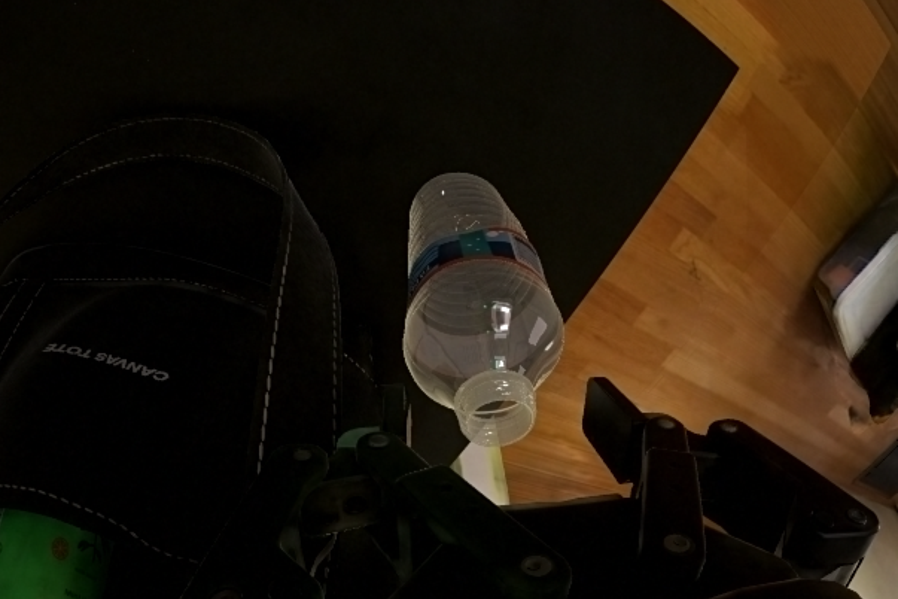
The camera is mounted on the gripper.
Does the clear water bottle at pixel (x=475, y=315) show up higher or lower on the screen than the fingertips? Higher
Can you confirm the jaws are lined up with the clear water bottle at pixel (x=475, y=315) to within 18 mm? No
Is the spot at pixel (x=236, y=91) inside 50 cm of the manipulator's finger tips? Yes
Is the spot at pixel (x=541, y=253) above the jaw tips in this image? Yes
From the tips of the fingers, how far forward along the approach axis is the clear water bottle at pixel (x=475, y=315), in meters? 0.011
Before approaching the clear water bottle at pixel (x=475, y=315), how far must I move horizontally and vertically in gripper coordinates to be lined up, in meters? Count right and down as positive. [-0.006, -0.028]
